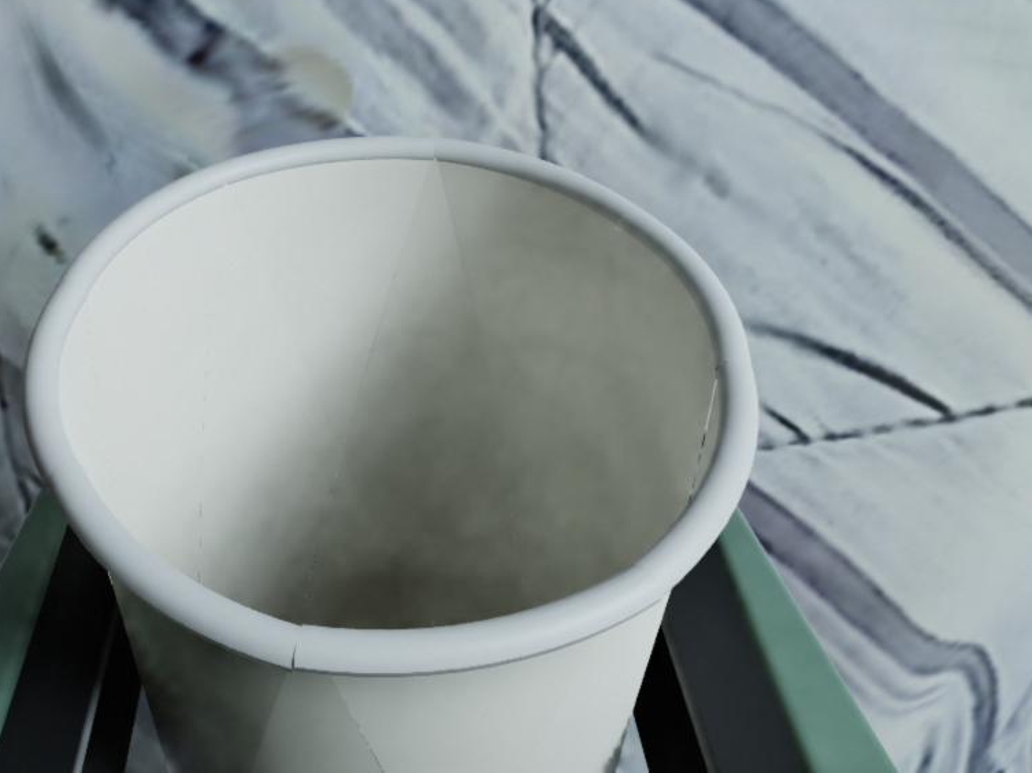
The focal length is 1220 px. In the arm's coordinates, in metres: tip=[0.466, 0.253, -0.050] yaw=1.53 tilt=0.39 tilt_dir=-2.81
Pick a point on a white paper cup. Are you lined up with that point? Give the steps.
White paper cup: pixel (497, 363)
Where the gripper would land: (395, 499)
Gap right in the picture ≈ 0.014 m
Gap up in the picture ≈ 0.022 m
Picture right, in the arm's axes = (cos(yaw), sin(yaw)) = (cos(1.53), sin(1.53)) = (0.041, 0.999)
Picture up, in the arm's axes = (-sin(yaw), cos(yaw)) = (-0.999, 0.041)
Move = gap right × picture right + gap up × picture up = 0.014 × (0.041, 0.999) + 0.022 × (-0.999, 0.041) = (-0.021, 0.015) m
New position = tip + move = (0.466, 0.253) + (-0.021, 0.015) = (0.445, 0.268) m
Distance to move = √((-0.021)² + 0.015²) = 0.026 m
Lined up (within 0.02 m)? 0.026 ≥ 0.02, so no
